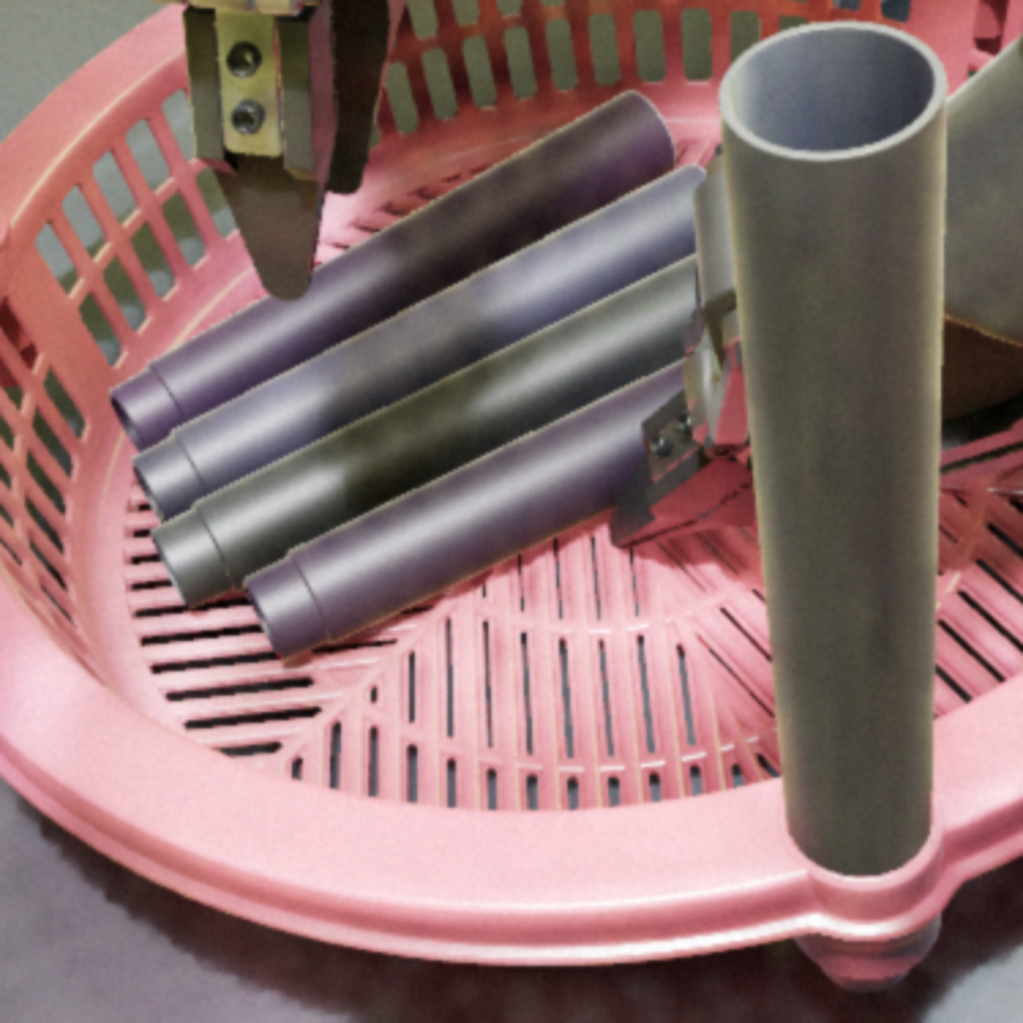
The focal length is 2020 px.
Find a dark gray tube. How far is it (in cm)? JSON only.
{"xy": [857, 707], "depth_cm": 28.0}
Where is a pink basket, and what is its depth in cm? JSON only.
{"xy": [118, 797], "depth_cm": 35.3}
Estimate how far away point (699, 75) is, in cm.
56.5
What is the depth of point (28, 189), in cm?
47.6
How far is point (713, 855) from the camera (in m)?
0.32
